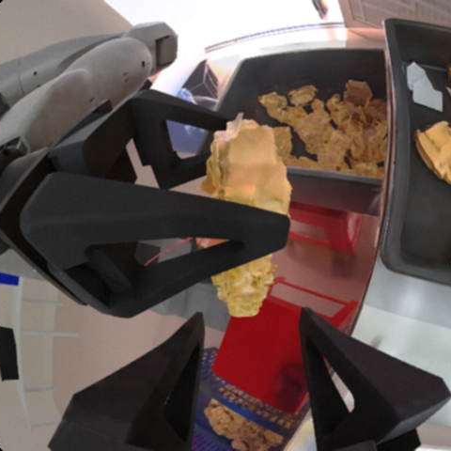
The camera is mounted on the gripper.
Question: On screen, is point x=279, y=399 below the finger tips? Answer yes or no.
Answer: Yes.

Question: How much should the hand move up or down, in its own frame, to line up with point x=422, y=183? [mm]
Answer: Go 52 mm up.

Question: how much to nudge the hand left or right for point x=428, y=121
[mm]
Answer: I'd say 279 mm to the right.

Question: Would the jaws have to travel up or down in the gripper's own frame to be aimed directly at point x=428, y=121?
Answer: Move the gripper up.

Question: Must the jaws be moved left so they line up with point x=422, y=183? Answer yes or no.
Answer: no

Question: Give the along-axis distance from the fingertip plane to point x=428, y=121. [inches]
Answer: Roughly 7.6 in ahead of the tips.

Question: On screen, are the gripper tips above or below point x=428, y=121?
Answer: In the image, the gripper tips are below point x=428, y=121.

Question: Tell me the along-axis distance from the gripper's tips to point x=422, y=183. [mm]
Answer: Point x=422, y=183: 151 mm.

